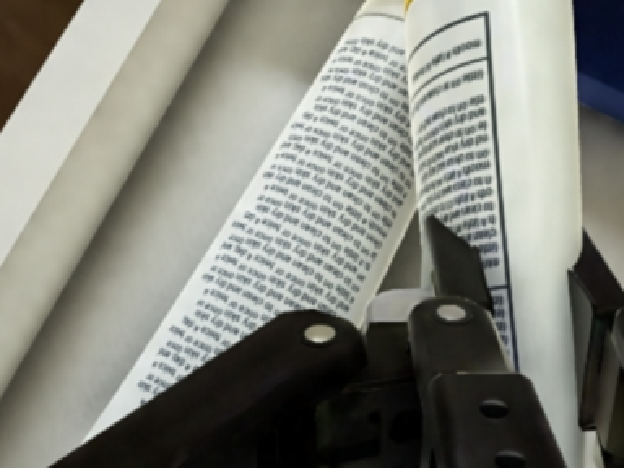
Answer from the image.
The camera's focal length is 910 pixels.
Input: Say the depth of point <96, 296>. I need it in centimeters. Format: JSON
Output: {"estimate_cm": 24.6}
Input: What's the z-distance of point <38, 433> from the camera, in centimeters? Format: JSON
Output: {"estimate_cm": 23.6}
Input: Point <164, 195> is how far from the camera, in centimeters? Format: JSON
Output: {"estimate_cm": 25.5}
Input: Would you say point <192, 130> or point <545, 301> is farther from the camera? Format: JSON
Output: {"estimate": "point <192, 130>"}
